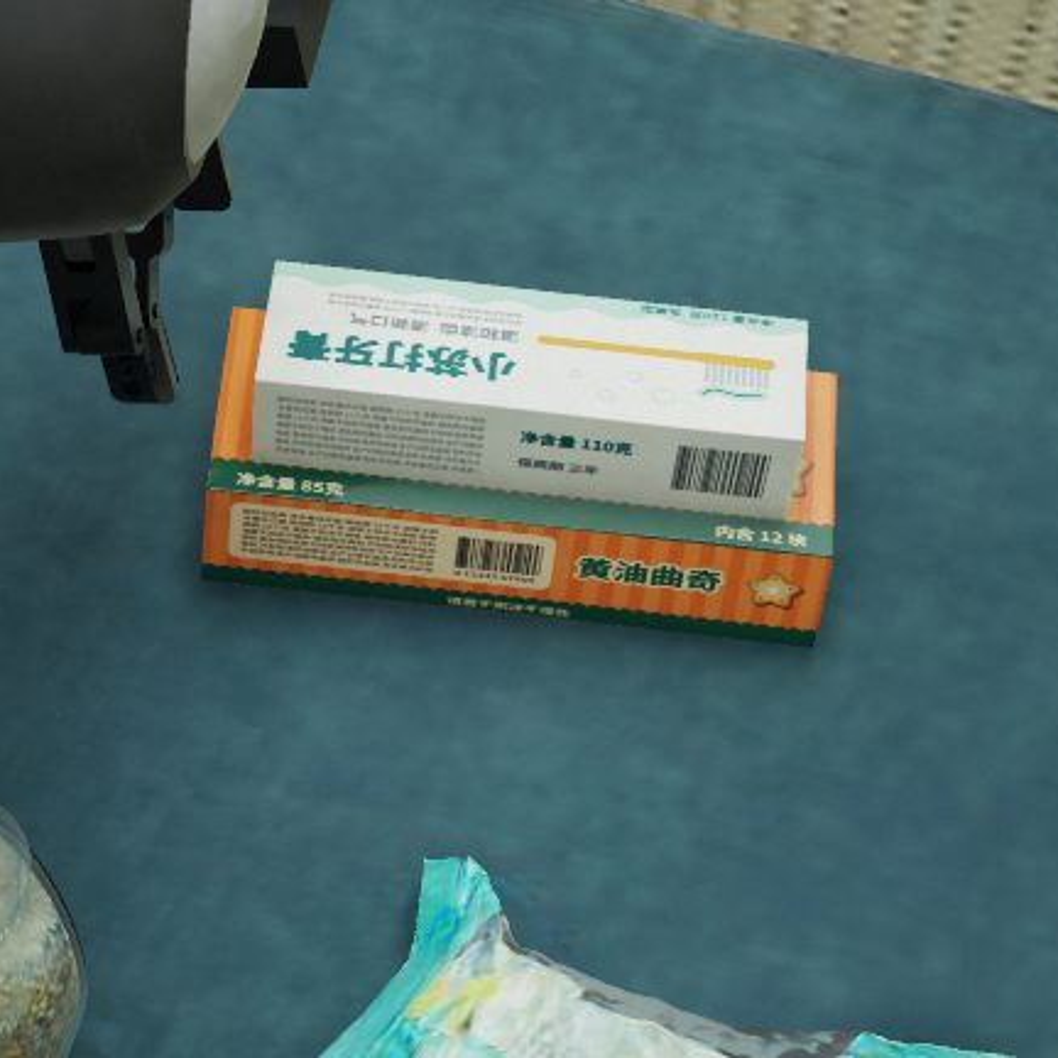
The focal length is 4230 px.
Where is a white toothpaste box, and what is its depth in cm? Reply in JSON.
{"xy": [611, 439], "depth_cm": 146.2}
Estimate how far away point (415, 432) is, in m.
1.468
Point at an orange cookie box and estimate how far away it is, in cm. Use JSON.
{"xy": [662, 554], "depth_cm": 148.5}
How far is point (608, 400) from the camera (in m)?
1.460
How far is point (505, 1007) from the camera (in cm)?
135.6
